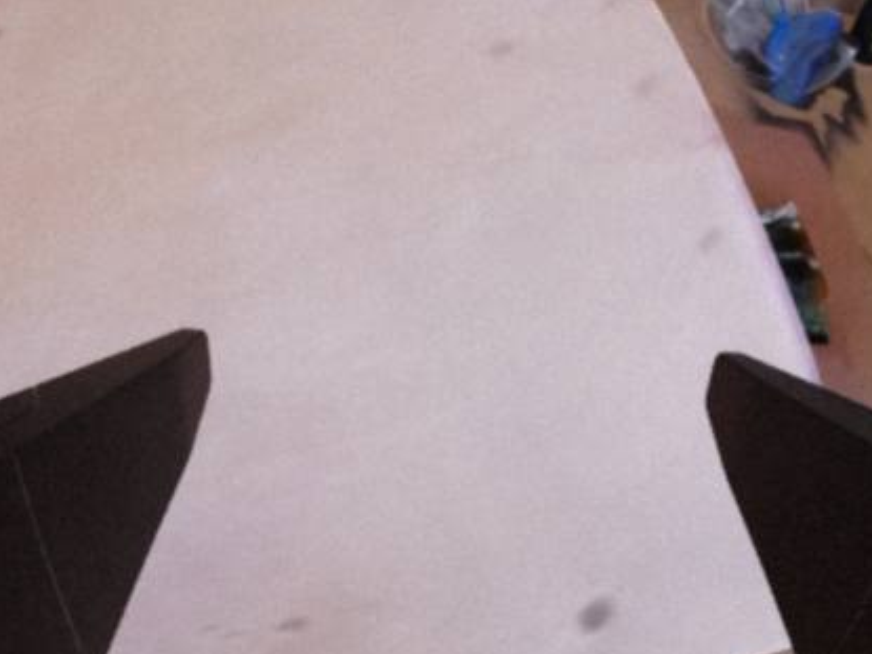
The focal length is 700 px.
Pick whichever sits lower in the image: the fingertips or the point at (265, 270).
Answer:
the fingertips
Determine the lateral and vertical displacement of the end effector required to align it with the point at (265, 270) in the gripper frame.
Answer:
57 mm left, 20 mm down
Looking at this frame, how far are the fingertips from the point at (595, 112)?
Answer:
195 mm
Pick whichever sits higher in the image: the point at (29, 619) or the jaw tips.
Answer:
the jaw tips
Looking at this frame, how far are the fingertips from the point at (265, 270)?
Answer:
118 mm
